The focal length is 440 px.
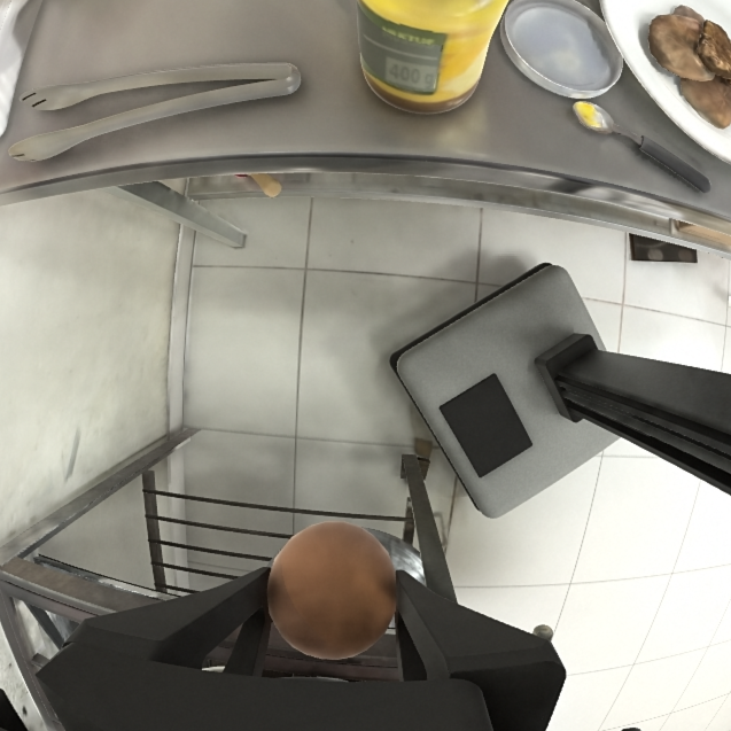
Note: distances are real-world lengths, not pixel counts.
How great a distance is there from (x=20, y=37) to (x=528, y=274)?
3.508ft

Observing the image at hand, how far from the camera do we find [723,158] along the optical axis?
0.805 feet

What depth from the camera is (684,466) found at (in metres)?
0.47

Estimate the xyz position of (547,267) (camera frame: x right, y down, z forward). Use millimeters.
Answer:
(425, -232, 961)

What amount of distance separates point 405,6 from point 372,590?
0.24 meters

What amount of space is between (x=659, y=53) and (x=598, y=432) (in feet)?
2.97

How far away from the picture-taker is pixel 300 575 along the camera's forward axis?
0.11 meters

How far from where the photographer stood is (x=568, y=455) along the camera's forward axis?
38.48 inches

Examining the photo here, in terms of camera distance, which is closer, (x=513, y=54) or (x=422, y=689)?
(x=422, y=689)

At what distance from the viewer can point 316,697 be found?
0.05 metres

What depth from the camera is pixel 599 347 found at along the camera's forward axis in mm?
952

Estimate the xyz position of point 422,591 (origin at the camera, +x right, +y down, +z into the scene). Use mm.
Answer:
(14, 56, 99)

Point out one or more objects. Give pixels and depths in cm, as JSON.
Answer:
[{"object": "round lid", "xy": [561, 59], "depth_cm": 26.0}, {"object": "brown egg", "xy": [343, 613], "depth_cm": 10.5}]

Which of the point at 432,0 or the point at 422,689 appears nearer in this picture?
the point at 422,689

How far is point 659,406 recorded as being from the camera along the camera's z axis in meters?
0.51

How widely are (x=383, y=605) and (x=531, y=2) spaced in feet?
1.33

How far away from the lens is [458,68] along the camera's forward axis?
221 mm

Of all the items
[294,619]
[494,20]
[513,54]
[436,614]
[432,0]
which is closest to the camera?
[436,614]
